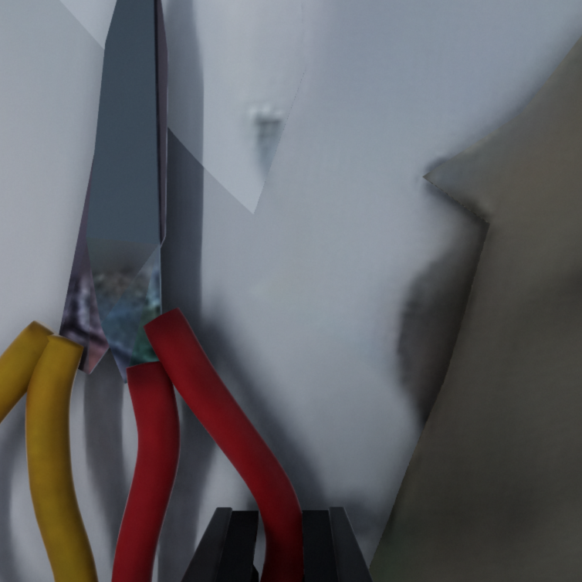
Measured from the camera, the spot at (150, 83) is 14.2 centimetres away.
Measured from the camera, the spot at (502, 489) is 15.6 centimetres away.
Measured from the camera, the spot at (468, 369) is 15.3 centimetres away.
